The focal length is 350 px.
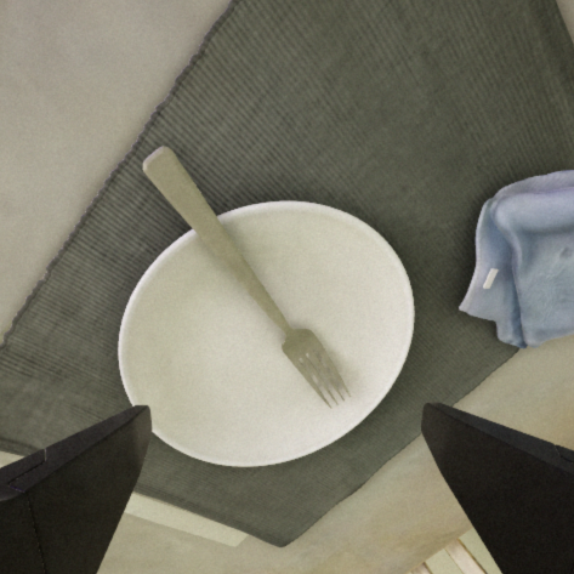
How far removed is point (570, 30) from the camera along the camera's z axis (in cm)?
24.0

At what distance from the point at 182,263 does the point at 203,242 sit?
1.7 cm

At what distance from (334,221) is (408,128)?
0.239 feet

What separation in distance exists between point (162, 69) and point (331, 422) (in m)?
0.251

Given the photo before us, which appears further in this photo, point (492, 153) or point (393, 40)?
point (492, 153)

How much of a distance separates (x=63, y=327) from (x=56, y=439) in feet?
0.305

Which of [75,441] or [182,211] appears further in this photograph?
[182,211]

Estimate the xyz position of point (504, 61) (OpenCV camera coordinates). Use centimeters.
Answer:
(11.9, -12.2, 22.9)

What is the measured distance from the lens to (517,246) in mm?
250

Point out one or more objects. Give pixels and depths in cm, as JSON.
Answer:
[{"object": "silver fork", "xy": [168, 175], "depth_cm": 16.5}, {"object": "blue cloth napkin", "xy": [533, 289], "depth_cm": 26.7}]

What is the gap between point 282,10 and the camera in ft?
0.615

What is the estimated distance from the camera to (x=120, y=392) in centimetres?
22.5

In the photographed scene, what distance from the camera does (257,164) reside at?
20.6 centimetres

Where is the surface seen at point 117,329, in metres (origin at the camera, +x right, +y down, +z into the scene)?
(-0.111, 0.030, 0.211)

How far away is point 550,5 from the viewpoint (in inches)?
8.87

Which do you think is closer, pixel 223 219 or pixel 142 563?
pixel 223 219

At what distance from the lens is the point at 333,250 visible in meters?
0.221

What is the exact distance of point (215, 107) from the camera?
0.191 m
